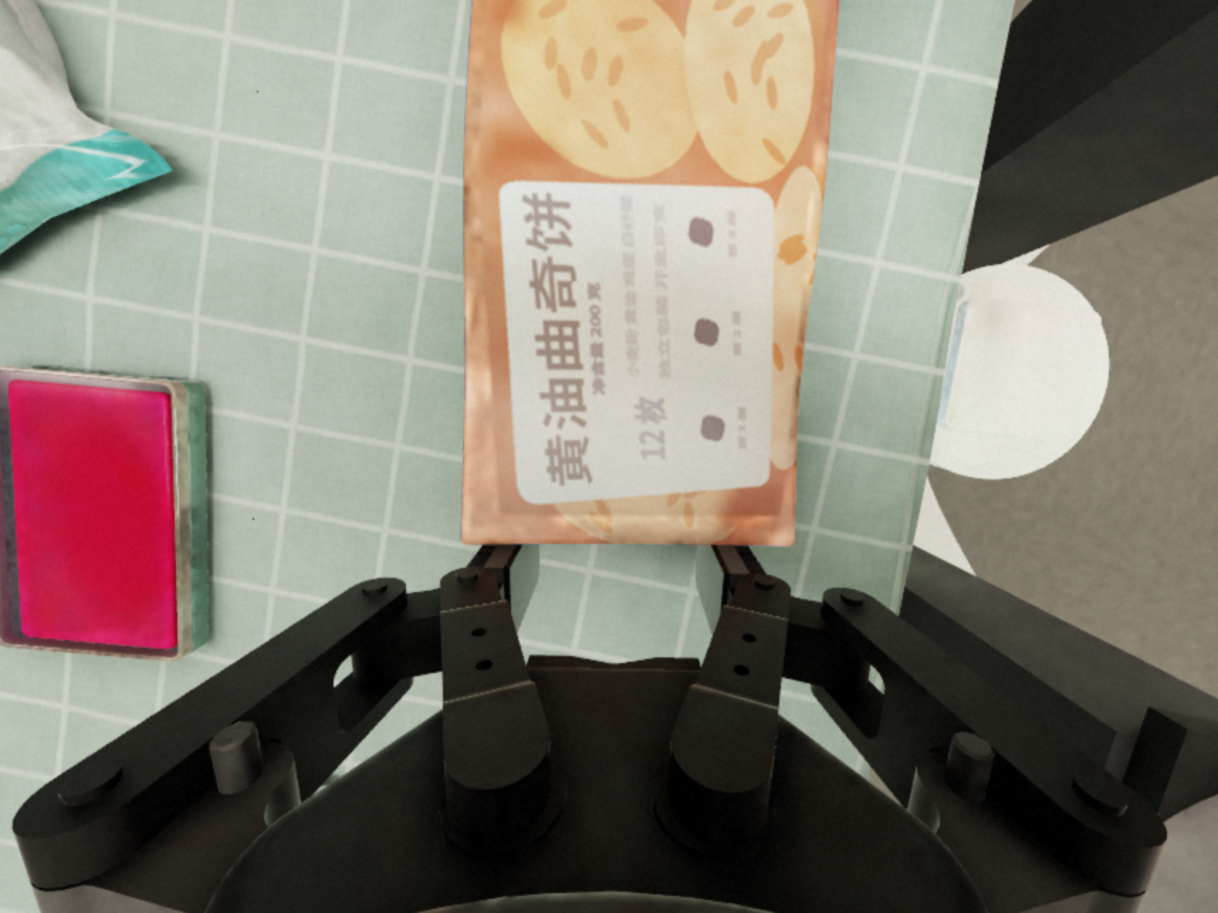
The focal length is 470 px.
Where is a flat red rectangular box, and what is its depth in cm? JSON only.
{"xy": [115, 551], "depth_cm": 20.2}
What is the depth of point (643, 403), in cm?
12.7
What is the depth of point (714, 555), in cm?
12.8
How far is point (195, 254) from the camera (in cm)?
20.2
